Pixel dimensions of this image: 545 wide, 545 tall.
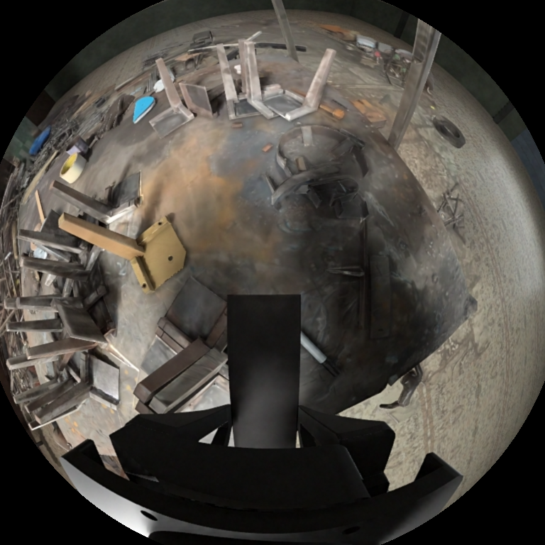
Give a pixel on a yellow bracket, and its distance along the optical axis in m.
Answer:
(154,257), 0.355 m

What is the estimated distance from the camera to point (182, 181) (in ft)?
1.268

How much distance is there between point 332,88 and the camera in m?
0.447

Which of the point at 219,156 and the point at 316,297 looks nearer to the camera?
the point at 316,297

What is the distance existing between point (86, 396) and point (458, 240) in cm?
232.5

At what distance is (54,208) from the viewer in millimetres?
394

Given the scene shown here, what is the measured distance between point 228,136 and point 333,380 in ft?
1.898

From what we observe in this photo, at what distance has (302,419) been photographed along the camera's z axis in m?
0.089

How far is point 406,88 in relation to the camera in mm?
218

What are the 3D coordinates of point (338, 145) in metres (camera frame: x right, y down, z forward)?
(0.159, -0.306, 0.401)

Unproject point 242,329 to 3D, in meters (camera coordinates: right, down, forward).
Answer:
(-0.017, 0.033, 0.112)

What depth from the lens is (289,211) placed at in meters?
0.372

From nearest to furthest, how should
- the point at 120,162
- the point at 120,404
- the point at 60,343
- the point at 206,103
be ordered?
1. the point at 60,343
2. the point at 120,404
3. the point at 206,103
4. the point at 120,162

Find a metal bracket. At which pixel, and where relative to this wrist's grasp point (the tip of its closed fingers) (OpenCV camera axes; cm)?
(160, 405), offset (-9.8, 3.1, 2.9)

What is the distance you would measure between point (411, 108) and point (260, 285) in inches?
19.63

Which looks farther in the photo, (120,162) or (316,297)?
(120,162)

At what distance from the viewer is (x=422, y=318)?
0.338 m

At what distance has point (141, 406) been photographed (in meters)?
0.139

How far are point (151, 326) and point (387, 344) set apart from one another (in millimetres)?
464
